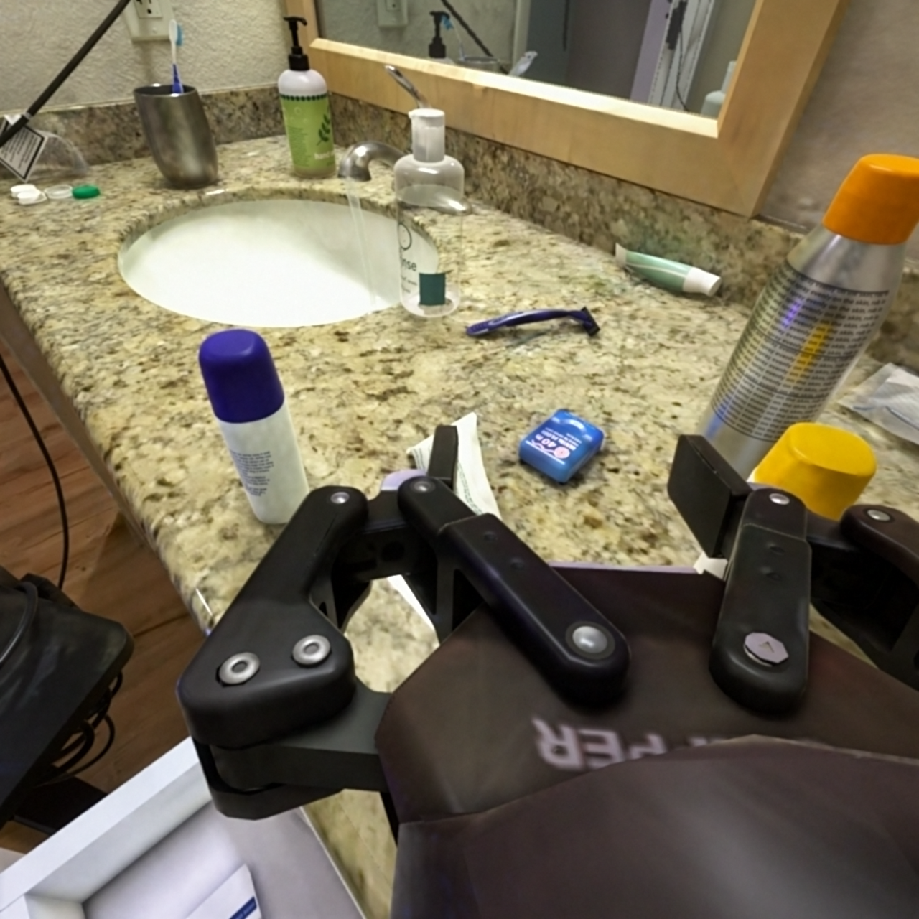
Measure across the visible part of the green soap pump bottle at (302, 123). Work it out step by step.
Actual span ≈ 6.5 cm
Opposite edges: (285, 126), (330, 119)
Span in pixels = sqrt((330 - 285)^2 + (126 - 119)^2) = 46 px
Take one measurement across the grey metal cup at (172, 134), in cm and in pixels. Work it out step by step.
Actual span ≈ 8.6 cm
Opposite edges: (147, 143), (208, 123)
Span in pixels = sqrt((208 - 147)^2 + (143 - 123)^2) = 64 px
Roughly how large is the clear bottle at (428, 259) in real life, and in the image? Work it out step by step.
Actual span ≈ 12.7 cm
Opposite edges: (428, 163), (428, 317)
Span in pixels = 317 - 163 = 154 px
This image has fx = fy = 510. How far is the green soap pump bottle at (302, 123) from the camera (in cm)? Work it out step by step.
Depth = focal length * actual span / span in pixels = 510 * 6.5 / 46 = 72.1 cm
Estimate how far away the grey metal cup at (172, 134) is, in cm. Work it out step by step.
Depth = focal length * actual span / span in pixels = 510 * 8.6 / 64 = 68.5 cm
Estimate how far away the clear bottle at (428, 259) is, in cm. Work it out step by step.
Depth = focal length * actual span / span in pixels = 510 * 12.7 / 154 = 42.1 cm
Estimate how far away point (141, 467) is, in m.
0.34
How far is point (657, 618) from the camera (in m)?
0.09
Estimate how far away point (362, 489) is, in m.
0.33
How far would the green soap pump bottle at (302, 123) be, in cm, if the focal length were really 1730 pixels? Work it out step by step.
Depth = focal length * actual span / span in pixels = 1730 * 6.5 / 46 = 244.5 cm
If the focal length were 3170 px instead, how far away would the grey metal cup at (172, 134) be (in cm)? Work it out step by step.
Depth = focal length * actual span / span in pixels = 3170 * 8.6 / 64 = 426.0 cm
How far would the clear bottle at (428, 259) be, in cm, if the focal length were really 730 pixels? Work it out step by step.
Depth = focal length * actual span / span in pixels = 730 * 12.7 / 154 = 60.2 cm
